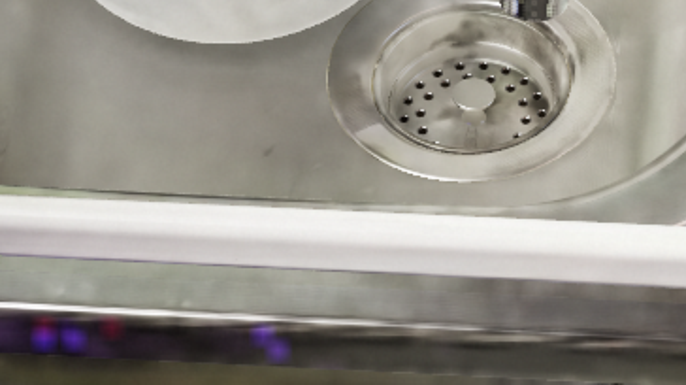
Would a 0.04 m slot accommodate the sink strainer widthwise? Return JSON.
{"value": false}
